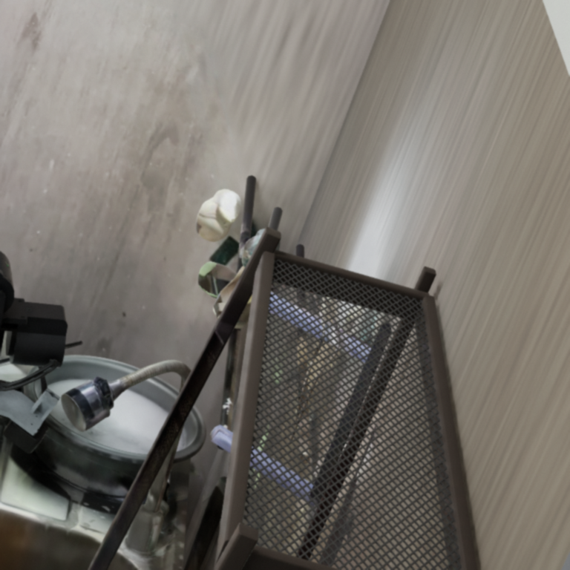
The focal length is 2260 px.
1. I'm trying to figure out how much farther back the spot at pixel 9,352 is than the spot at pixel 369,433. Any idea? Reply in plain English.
How much farther the spot at pixel 9,352 is than the spot at pixel 369,433 from the camera: 2.8 feet.
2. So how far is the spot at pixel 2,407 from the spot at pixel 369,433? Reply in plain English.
The Euclidean distance from the spot at pixel 2,407 to the spot at pixel 369,433 measures 3.1 feet.
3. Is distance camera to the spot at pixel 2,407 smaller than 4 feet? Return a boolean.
false
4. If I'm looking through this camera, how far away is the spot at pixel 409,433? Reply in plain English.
The distance between the camera and the spot at pixel 409,433 comes out to 6.0 feet.
